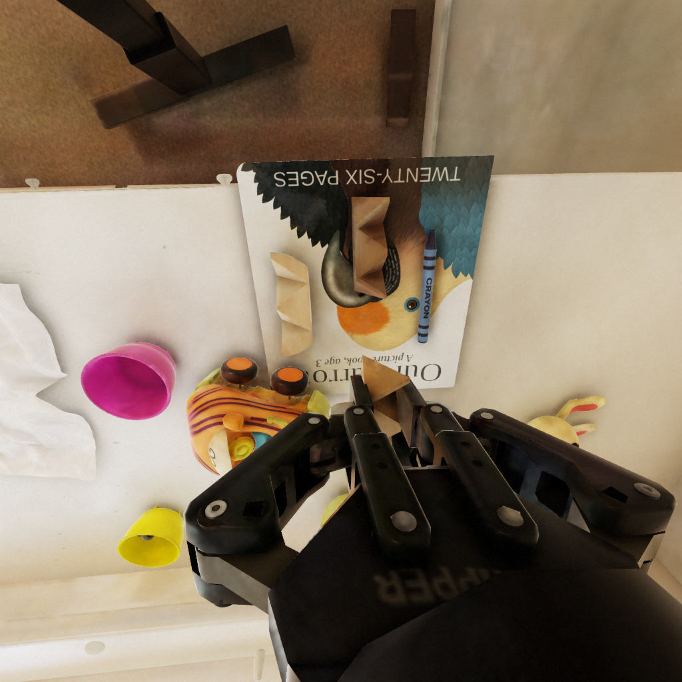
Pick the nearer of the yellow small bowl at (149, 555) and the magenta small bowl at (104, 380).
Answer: the magenta small bowl
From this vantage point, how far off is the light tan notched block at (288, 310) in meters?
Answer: 0.210m or so.
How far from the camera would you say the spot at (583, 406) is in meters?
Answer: It's about 0.306m away.
